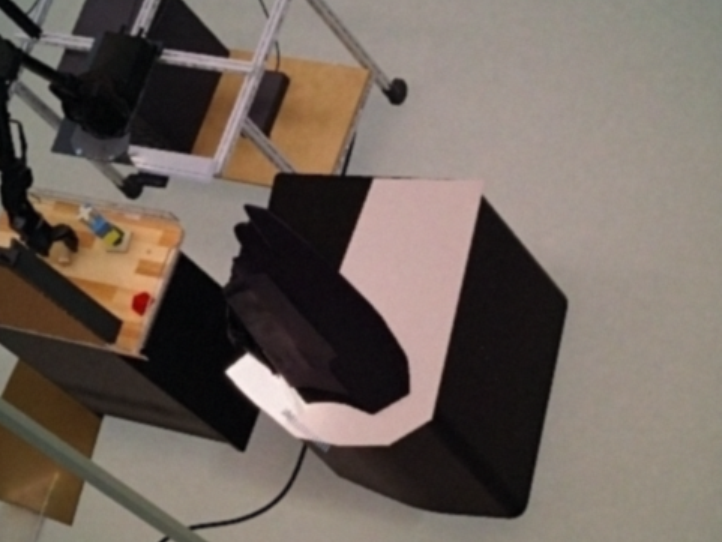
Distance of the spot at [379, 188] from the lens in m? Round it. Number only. 4.5
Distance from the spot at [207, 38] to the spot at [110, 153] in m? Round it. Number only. 0.5
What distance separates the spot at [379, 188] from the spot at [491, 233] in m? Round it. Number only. 0.2
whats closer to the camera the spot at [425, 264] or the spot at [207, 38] spot at [425, 264]
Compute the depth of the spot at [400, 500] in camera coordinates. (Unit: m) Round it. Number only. 4.8
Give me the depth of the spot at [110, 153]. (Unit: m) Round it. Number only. 4.7
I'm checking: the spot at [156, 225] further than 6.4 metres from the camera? No
